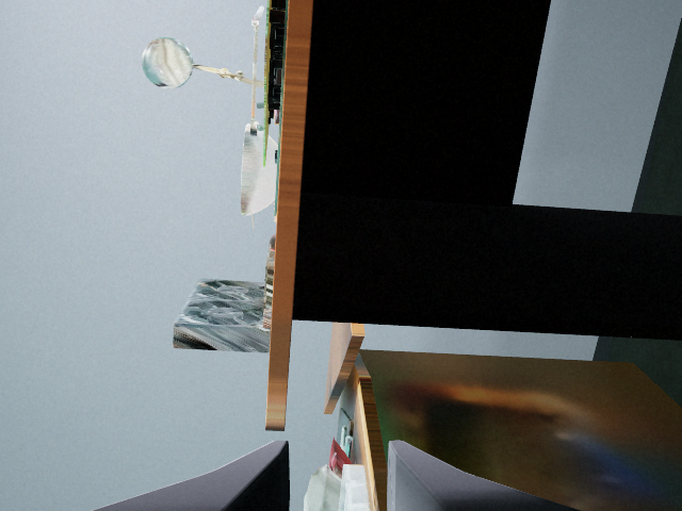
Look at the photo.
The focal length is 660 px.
Gripper aimed at the spot at pixel (266, 68), within 4.5 centimeters?
A) Yes
B) No
B)

Estimate the camera's range to the spot at pixel (266, 68).
A) 50 centimeters
B) 83 centimeters
A)

